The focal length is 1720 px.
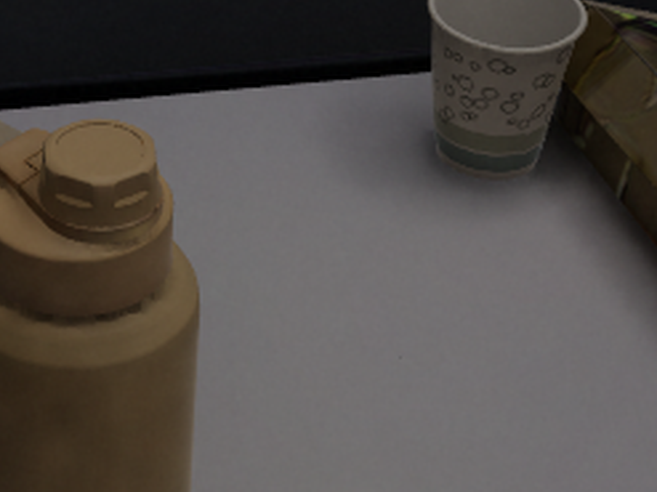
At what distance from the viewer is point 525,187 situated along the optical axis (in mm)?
1032

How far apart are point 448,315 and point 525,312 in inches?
1.65

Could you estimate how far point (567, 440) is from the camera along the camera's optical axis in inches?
33.96

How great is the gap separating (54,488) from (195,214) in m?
0.38

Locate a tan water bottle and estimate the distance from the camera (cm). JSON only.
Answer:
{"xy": [51, 445], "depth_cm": 60.8}

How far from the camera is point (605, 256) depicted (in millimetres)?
984

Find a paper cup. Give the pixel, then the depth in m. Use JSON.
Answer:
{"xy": [488, 121], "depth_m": 0.996}

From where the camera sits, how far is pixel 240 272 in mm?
946

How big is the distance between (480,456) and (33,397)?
12.29 inches

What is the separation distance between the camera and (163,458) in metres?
0.63

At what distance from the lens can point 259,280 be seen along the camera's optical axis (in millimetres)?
942

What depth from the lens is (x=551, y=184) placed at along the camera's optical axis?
3.401ft

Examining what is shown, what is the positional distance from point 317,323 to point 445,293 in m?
0.08

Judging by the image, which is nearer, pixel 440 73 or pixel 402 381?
pixel 402 381

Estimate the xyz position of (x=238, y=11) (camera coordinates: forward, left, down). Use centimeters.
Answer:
(229.3, 12.0, -31.2)

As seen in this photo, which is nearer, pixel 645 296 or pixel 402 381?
pixel 402 381

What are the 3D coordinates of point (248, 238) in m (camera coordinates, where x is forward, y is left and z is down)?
(0.971, 0.045, -0.004)

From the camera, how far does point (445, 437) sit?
856mm
